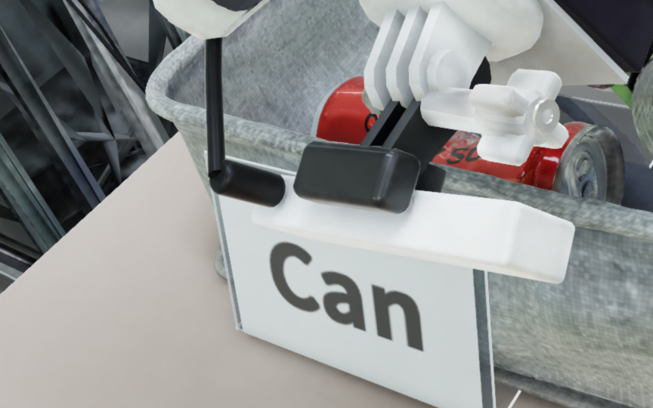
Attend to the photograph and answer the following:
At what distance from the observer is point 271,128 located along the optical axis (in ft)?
1.169

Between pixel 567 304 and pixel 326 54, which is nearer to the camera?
pixel 567 304

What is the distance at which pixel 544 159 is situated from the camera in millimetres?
357

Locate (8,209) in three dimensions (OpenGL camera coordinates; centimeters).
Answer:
(-53.9, -0.9, -175.5)

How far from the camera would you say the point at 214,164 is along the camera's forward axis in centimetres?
23.3

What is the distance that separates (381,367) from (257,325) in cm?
6.2

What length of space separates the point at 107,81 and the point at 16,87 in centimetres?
18.2

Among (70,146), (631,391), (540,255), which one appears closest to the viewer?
(540,255)

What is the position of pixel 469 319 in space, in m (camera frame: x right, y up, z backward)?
(0.046, -0.037, -0.332)

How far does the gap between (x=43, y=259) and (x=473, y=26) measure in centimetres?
33.3

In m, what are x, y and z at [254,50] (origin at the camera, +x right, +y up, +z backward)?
(-0.032, 0.069, -0.460)

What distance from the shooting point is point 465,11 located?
215 mm

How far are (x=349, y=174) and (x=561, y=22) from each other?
57 mm

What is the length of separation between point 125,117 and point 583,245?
1.462 meters

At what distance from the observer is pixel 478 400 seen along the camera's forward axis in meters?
0.346

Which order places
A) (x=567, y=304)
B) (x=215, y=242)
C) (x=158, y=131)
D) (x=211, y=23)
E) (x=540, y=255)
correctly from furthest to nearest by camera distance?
(x=158, y=131) > (x=215, y=242) > (x=567, y=304) > (x=211, y=23) > (x=540, y=255)

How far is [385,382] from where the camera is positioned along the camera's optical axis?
0.373 m

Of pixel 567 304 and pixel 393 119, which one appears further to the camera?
pixel 567 304

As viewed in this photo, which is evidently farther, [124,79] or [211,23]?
[124,79]

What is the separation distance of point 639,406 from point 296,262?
0.128m

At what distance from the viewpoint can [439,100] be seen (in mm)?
209

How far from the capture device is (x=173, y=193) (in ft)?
1.663

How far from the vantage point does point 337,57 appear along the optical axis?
1.638ft
